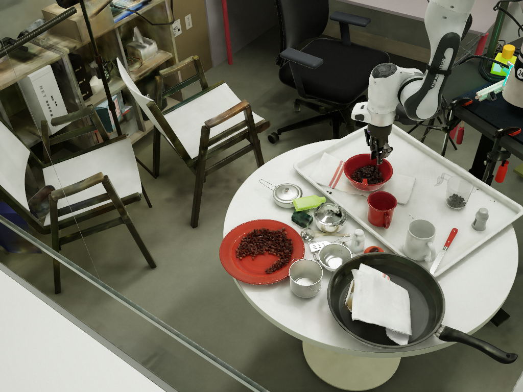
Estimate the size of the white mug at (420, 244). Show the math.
True size ≈ 12.3 cm
Edge pixels: (417, 260), (425, 220)
Apparent size = √((425 - 417)² + (260 - 220)²) = 41 px
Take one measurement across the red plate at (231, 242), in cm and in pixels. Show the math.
True size ≈ 26.1 cm
Edge pixels: (219, 251), (304, 251)
Apparent size = 304 - 219 = 85 px
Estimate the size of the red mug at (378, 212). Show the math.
True size ≈ 11.5 cm
Edge pixels: (374, 226), (385, 191)
Apparent size = √((385 - 374)² + (226 - 191)²) = 37 px
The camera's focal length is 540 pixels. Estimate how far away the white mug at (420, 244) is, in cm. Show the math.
Distance = focal length · true size / apparent size = 540 · 12.3 / 41 = 162.0 cm
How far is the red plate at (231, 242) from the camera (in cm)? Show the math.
Distance = focal length · true size / apparent size = 540 · 26.1 / 85 = 165.8 cm
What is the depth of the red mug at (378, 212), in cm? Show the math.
Distance = focal length · true size / apparent size = 540 · 11.5 / 37 = 167.8 cm
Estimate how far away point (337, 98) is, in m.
2.761
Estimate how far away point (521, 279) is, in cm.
243.1
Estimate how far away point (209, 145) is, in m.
2.491
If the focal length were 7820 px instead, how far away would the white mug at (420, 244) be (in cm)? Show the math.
Distance = focal length · true size / apparent size = 7820 · 12.3 / 41 = 2346.0 cm
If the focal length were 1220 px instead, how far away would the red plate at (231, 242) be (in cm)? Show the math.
Distance = focal length · true size / apparent size = 1220 · 26.1 / 85 = 374.6 cm
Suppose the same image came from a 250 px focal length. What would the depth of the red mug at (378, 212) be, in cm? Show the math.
Distance = focal length · true size / apparent size = 250 · 11.5 / 37 = 77.7 cm
